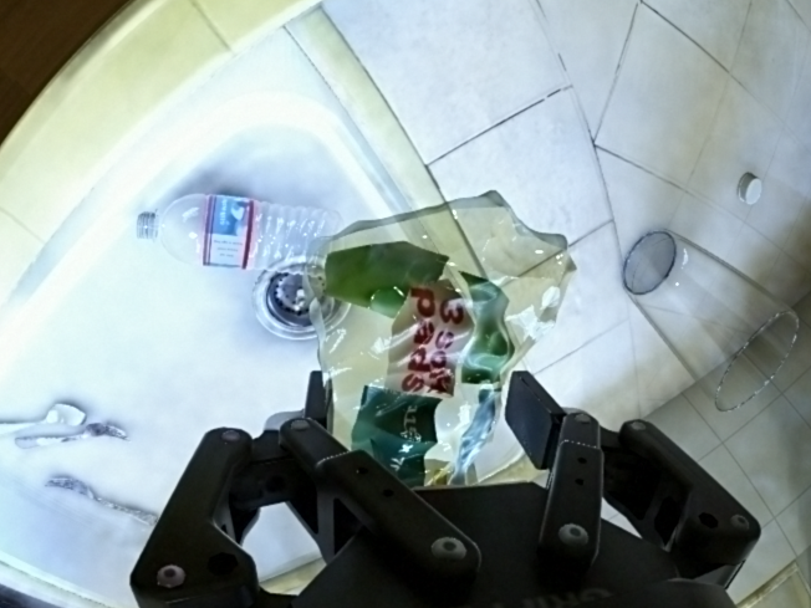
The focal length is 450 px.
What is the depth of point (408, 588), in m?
0.071
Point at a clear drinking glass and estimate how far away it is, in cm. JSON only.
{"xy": [724, 328], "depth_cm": 20.1}
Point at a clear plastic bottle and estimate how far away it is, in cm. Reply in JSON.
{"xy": [239, 221], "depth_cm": 35.4}
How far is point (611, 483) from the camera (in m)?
0.118
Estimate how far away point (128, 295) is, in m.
0.441
